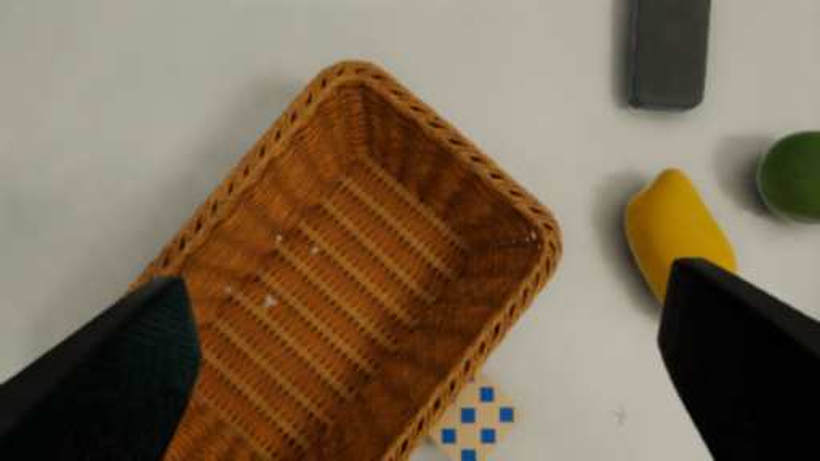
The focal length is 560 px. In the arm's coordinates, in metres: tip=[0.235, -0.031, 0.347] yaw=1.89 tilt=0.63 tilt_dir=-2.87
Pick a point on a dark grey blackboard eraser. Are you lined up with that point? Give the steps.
Dark grey blackboard eraser: pixel (675, 42)
Where the gripper would land, going straight down: (400, 294)
Error right in the image: about 0.220 m
Error up in the image: about 0.187 m
Image right, in the arm's axes = (cos(yaw), sin(yaw)) = (cos(1.89), sin(1.89)) = (-0.314, 0.949)
Image up, in the arm's axes = (-sin(yaw), cos(yaw)) = (-0.949, -0.314)
Move = error right * image right + error up * image up = 0.220 * (-0.314, 0.949) + 0.187 * (-0.949, -0.314) = (-0.247, 0.150) m
Target = tip + move = (0.235, -0.031) + (-0.247, 0.150) = (-0.012, 0.119) m
Distance to move = sqrt((-0.247)^2 + 0.150^2) = 0.289 m
Lined up (within 0.02 m)? 0.289 >= 0.02, so no
